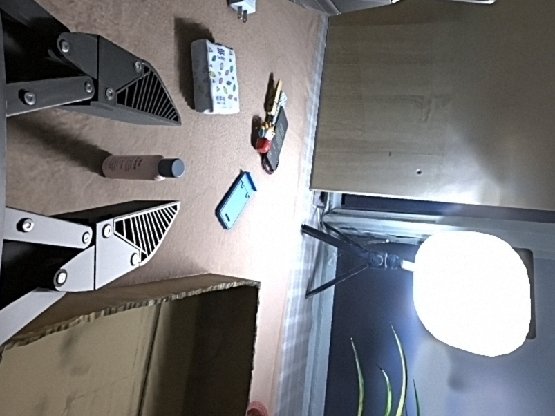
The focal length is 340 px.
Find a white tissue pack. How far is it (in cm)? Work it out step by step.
Pixel: (213, 70)
Edge pixels: (212, 42), (217, 113)
Apparent size = √((217 - 212)² + (113 - 42)²) = 71 px
Actual size ≈ 7.9 cm
Distance from the camera = focal length · actual size / apparent size = 340 · 7.9 / 71 = 37.8 cm
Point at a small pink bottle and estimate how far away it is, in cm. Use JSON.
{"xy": [117, 166], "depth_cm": 27.7}
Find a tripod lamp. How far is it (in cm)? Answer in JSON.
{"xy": [379, 261], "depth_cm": 63.7}
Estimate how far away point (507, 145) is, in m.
0.650
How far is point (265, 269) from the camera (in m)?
0.544
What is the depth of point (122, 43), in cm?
30.3
